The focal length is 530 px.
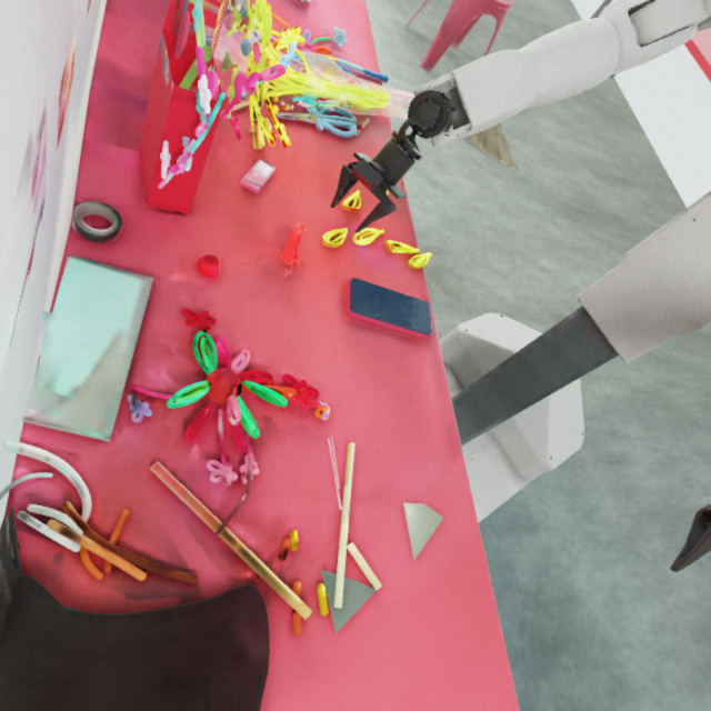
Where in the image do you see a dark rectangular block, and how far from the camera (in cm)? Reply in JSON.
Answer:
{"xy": [394, 310], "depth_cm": 92.1}

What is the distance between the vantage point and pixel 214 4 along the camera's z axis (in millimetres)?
775

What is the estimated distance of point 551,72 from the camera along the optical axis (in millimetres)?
837

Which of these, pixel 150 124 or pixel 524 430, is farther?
pixel 524 430

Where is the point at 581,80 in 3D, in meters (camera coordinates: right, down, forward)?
(0.364, -0.443, 0.860)

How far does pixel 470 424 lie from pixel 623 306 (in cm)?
52.8

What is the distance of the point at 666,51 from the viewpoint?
930 mm

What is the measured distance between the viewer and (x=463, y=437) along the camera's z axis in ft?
4.744

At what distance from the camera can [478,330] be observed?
61.45 inches

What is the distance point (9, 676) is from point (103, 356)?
339 mm

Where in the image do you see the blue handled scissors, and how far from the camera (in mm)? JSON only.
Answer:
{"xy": [318, 119], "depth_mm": 1099}

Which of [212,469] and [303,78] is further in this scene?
[303,78]

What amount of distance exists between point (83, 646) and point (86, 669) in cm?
2.2

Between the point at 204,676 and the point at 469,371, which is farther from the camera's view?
the point at 469,371

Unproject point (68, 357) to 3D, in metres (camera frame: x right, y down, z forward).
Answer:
(-0.337, 0.002, 0.626)

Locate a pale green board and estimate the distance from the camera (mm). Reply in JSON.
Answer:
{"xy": [96, 286], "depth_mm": 698}

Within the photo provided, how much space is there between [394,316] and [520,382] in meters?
0.490

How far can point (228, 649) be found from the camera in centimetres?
54.1

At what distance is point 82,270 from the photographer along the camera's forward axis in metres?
0.699

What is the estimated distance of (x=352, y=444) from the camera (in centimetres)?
76.0
